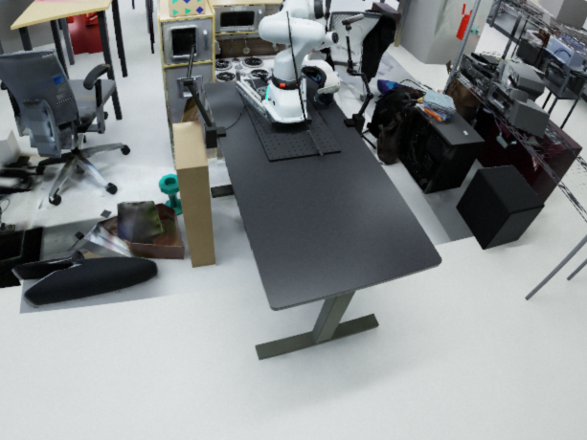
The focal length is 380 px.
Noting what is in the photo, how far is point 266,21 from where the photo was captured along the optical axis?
1.266 meters

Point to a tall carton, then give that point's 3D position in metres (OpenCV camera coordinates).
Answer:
(191, 129), at (-0.432, -0.381, 1.520)

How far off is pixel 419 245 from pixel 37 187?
7.560 feet

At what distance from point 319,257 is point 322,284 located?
9.5 cm

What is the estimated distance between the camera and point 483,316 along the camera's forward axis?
187.6 cm

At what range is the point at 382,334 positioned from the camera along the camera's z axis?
5.782 ft

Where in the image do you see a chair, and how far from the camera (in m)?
(48,115), 1.602 m

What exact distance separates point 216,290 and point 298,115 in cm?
93.1

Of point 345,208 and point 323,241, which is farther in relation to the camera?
point 345,208

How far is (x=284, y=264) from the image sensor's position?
1.123 meters

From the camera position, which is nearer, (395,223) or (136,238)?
(395,223)

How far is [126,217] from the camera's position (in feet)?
5.967

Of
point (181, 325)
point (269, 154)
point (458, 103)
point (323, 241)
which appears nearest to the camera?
point (323, 241)

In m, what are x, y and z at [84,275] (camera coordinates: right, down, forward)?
(-0.993, 0.272, 1.597)

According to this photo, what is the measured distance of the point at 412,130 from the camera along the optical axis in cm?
248.9

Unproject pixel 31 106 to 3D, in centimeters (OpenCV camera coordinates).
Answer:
(-134.2, -57.7, 154.4)

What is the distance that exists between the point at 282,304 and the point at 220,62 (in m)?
1.689

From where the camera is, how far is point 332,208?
129.4 centimetres

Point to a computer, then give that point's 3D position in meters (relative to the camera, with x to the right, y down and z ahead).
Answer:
(434, 162), at (0.933, -0.380, 2.360)

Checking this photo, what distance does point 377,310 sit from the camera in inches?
72.71
